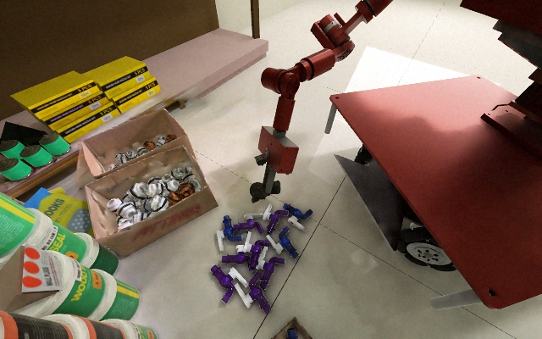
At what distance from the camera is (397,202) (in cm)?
55.2

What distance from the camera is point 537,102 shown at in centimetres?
50.8

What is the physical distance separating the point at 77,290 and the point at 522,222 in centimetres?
78.3

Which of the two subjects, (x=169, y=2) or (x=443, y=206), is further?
(x=169, y=2)

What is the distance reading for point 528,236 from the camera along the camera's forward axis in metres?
0.36

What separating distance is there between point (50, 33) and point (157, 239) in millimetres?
939

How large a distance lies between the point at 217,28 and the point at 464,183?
1.65 m

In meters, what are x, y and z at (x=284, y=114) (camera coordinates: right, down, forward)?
(0.033, -0.137, 0.520)

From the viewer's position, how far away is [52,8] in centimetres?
79.6

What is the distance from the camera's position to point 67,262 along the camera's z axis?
33.7 cm

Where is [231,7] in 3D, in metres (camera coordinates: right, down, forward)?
(-0.296, -1.221, 1.558)

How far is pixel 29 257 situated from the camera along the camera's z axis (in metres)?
0.30

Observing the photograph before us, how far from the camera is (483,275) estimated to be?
0.32 metres

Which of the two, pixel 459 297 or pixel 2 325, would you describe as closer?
pixel 2 325

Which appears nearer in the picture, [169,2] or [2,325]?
[2,325]

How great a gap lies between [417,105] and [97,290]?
884 millimetres

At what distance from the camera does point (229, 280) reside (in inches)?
20.92
